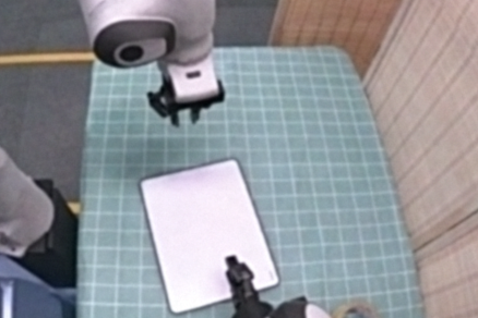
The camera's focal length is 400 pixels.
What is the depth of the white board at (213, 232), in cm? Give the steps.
True span: about 22.6 cm
Edge pixels: (154, 248), (259, 220)
Span in the image = sqrt((259 - 154)^2 + (248 - 220)^2) = 109 px
Depth = focal length * true span / span in the image = 400 * 22.6 / 109 = 82.9 cm
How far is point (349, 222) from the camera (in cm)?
82.4
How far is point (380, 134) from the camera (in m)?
0.97
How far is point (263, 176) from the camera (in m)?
0.88
